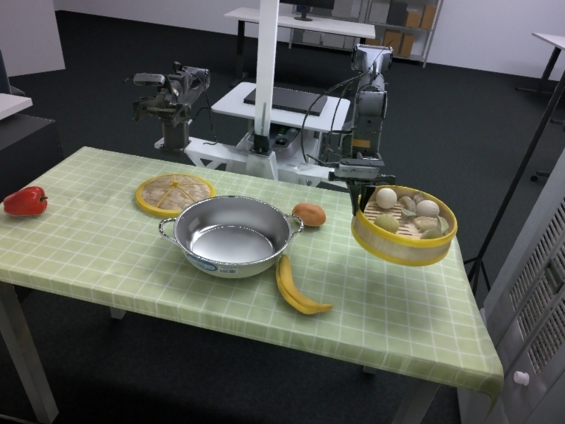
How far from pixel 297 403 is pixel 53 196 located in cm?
106.0

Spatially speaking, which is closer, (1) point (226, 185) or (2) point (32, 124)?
(1) point (226, 185)

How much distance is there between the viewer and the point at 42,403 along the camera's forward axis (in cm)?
124.9

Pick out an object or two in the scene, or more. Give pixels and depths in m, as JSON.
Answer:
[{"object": "red bell pepper", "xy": [12, 203], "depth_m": 0.994}, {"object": "orange brown potato", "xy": [304, 211], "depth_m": 1.087}, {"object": "small white dumpling", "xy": [429, 224], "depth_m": 0.896}, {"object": "silver pot", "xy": [214, 226], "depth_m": 1.073}, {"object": "round white bun", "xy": [386, 199], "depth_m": 0.944}, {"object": "yellow banana", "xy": [282, 265], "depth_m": 0.918}]

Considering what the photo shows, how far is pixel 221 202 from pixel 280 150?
0.495 m

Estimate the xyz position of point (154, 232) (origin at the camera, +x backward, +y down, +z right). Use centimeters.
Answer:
(-103.1, 5.3, -32.4)

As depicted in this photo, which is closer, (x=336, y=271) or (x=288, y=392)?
(x=336, y=271)

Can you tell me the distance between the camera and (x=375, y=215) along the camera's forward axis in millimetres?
943

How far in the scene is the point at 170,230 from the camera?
1045 millimetres

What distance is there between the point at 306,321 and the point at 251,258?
0.222 m

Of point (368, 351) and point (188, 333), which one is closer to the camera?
point (368, 351)

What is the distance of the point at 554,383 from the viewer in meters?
0.901

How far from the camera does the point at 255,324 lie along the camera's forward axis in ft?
2.691

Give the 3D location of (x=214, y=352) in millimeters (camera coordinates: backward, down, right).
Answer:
(-1608, 555, -269)

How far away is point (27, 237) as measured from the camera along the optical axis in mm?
967

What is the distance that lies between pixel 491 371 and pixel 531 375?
0.311 m

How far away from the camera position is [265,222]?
107.4 cm

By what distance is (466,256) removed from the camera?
230.6 cm
